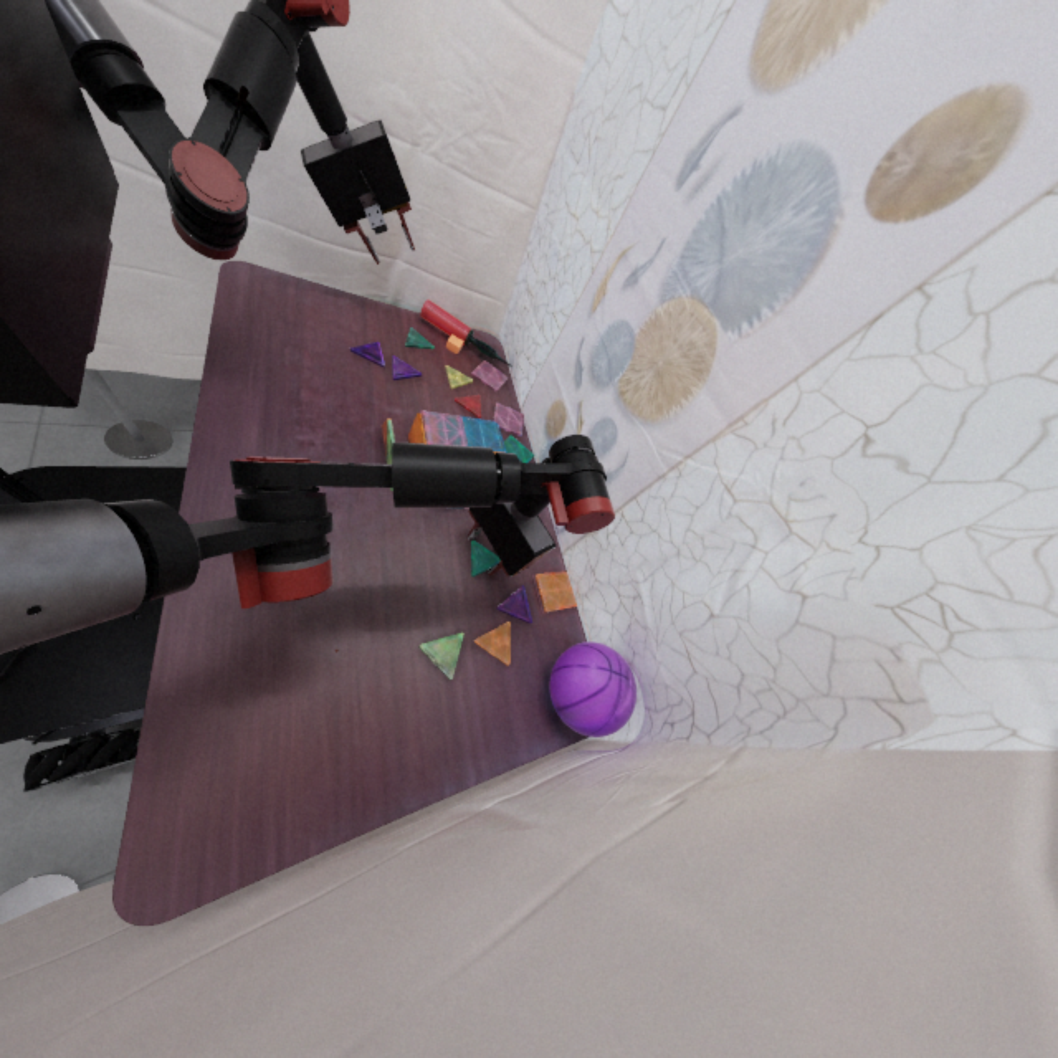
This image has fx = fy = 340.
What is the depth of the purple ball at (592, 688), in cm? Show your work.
Actual size: about 13.1 cm
Edges: (562, 720), (624, 657)
Size in pixels = sqrt((624 - 562)^2 + (720 - 657)^2) = 88 px
Depth = focal length * actual size / size in pixels = 340 * 13.1 / 88 = 50.6 cm
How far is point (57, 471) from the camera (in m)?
0.74
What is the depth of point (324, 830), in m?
0.38
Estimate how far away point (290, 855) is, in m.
0.36
